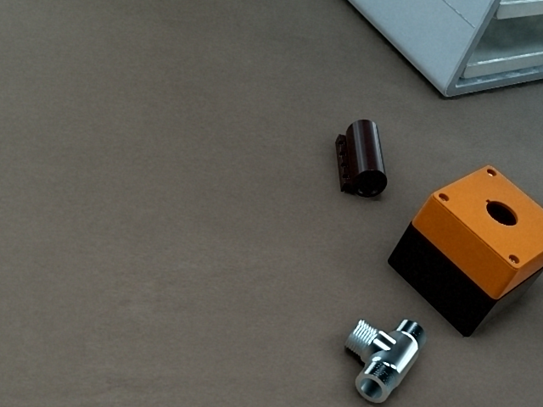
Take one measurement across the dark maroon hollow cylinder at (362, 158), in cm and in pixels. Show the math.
Real size: about 3.7 cm
Endpoints: (337, 161), (382, 156)
Size in pixels = sqrt((382 - 337)^2 + (161 - 156)^2) = 45 px
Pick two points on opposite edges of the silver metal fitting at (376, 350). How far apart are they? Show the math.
Real size: about 4.0 cm
Endpoints: (351, 333), (407, 372)
Size in pixels = sqrt((407 - 351)^2 + (372 - 333)^2) = 68 px
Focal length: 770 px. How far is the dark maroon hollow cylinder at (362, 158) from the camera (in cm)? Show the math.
Distance from the camera = focal length * real size / size in pixels = 770 * 3.7 / 45 = 63.3 cm
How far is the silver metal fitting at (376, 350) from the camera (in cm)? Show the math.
Distance from the camera = focal length * real size / size in pixels = 770 * 4.0 / 68 = 45.3 cm
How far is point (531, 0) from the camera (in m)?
0.691
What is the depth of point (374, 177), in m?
0.591
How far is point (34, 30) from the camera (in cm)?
60.6
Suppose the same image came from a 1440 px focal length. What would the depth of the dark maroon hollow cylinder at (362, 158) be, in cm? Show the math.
Distance from the camera = focal length * real size / size in pixels = 1440 * 3.7 / 45 = 118.4 cm
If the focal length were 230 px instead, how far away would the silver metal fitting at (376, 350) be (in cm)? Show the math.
Distance from the camera = focal length * real size / size in pixels = 230 * 4.0 / 68 = 13.5 cm
